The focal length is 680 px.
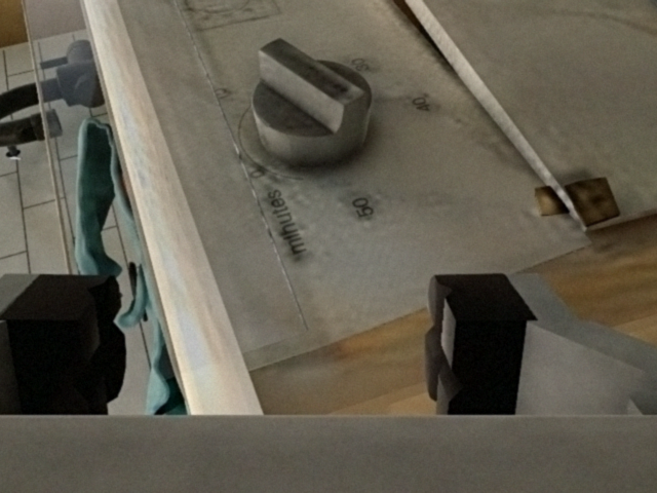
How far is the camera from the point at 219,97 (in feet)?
0.802

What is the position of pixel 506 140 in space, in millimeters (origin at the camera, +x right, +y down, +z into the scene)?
(59, -35, 227)

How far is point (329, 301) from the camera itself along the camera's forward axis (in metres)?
0.188

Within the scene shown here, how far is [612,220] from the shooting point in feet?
0.663

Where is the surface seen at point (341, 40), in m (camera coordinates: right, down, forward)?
(0.005, -0.080, 0.264)

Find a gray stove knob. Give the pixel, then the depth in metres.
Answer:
(296, 112), 0.216 metres

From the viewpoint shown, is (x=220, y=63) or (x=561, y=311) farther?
(x=220, y=63)

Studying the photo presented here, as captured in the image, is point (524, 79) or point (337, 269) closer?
point (337, 269)

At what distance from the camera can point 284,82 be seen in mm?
218

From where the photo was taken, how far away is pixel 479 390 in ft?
0.271

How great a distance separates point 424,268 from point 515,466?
156 mm

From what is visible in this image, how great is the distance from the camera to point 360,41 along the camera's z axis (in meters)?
0.264

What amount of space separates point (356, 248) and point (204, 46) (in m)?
0.116

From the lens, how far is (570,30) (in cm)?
25.1

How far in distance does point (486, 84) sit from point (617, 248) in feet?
0.238

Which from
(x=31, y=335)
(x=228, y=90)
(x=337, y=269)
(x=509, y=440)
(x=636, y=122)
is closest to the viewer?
(x=509, y=440)

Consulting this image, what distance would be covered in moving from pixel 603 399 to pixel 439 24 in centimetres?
20.7

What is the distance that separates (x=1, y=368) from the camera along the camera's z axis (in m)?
0.078
